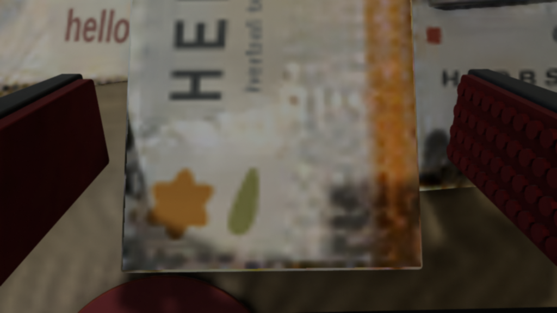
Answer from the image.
gripper to the surface at column 415, row 76: go left or go right?

right

gripper to the surface at column 439, row 166: go left or go right?

right

gripper to the surface at column 394, row 5: go left or go right?

right

What's the approach distance from the fingertips to the surface at column 415, row 76 in metres?

0.049

In the wrist image, what vertical offset does the surface at column 439, row 166 have from the end effector's pointing axis in metres?

0.034 down

